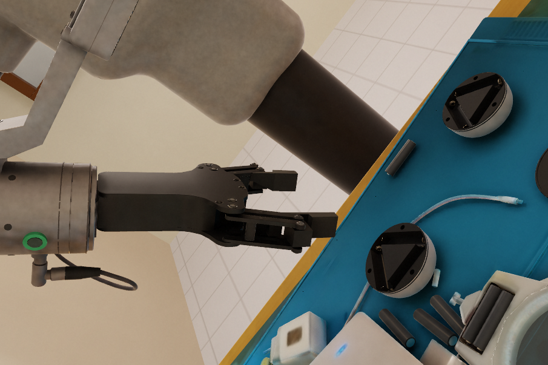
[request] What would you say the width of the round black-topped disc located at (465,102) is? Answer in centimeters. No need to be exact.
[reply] 6
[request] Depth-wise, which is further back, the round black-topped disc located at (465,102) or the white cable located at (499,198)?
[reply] round black-topped disc
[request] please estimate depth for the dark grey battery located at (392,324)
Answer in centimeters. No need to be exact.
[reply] 45
